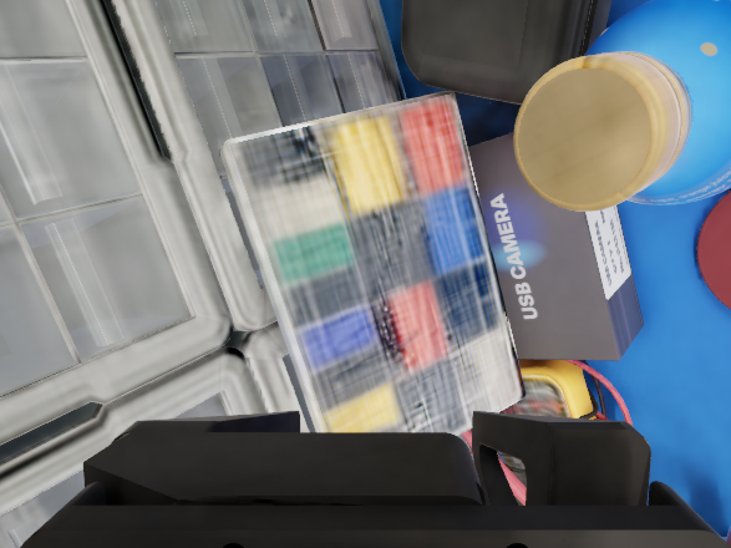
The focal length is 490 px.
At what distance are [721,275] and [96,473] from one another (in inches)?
11.78

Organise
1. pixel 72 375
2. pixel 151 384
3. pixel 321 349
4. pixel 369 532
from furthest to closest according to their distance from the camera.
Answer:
pixel 321 349 → pixel 151 384 → pixel 72 375 → pixel 369 532

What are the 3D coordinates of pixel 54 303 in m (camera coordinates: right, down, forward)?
(-0.126, 0.012, 0.207)

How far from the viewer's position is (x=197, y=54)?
0.258 metres

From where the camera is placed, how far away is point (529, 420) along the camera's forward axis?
0.352 feet

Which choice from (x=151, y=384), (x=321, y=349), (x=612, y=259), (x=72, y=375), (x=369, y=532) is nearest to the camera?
(x=369, y=532)

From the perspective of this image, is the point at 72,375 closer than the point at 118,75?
Yes

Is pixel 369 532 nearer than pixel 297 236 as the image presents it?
Yes

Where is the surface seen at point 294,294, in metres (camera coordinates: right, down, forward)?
(-0.034, 0.010, 0.242)

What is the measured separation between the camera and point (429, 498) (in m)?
0.073

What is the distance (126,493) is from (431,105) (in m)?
0.234

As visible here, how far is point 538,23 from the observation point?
221mm

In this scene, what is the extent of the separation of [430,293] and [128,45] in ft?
0.628

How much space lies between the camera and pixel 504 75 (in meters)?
0.239

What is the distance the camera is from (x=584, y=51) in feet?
0.797

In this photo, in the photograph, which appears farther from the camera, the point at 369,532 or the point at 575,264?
the point at 575,264

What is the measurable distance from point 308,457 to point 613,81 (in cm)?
8.6

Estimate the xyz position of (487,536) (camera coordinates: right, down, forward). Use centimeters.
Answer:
(1.7, 3.7, 6.7)

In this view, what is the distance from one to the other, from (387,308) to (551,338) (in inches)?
4.19

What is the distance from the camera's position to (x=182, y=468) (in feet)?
0.293

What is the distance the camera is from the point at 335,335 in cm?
25.2

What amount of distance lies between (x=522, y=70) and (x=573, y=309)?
133 millimetres

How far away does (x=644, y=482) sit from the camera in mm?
95
